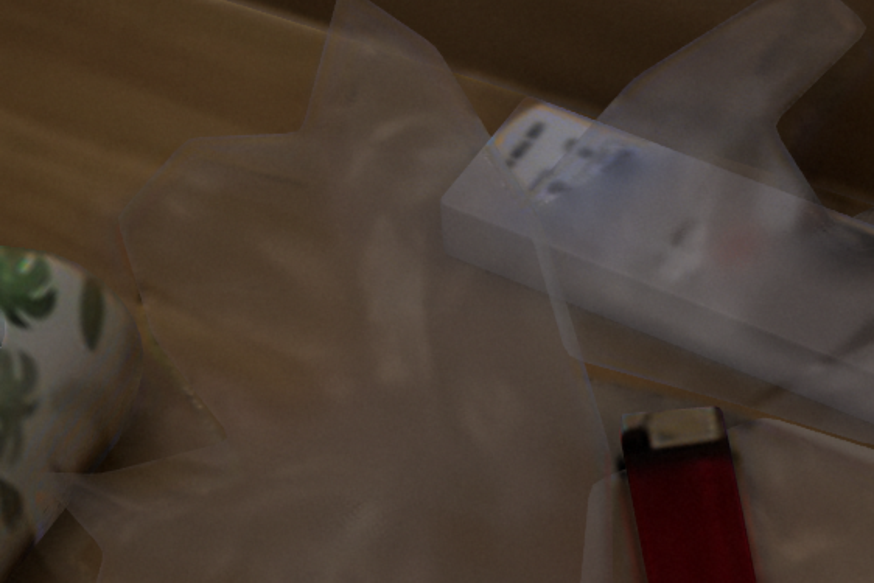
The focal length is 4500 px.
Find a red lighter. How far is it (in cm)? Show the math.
Position in the image: (703, 543)
Edges: (634, 509), (738, 489)
Size in the image = sqrt((738 - 634)^2 + (509 - 489)^2) = 106 px
Physical size ≈ 2.1 cm
Depth = focal length * physical size / size in the image = 4500 * 2.1 / 106 = 89.2 cm
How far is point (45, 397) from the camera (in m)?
0.889
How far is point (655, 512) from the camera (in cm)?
90.0
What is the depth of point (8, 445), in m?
0.880
